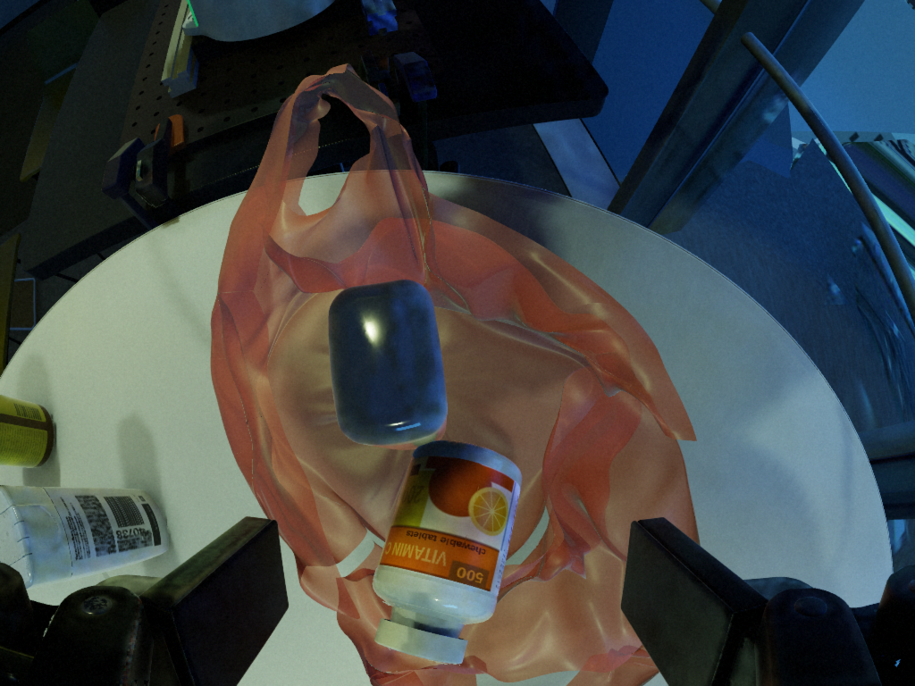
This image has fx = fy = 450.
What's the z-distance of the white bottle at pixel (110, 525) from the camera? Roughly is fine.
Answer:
Depth: 17 centimeters.
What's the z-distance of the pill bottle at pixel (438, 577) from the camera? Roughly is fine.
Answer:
Depth: 16 centimeters.
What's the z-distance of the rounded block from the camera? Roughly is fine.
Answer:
Depth: 15 centimeters.
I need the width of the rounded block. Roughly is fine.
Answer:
Roughly 4 centimeters.
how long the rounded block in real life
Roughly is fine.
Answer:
Looks like 6 centimeters.
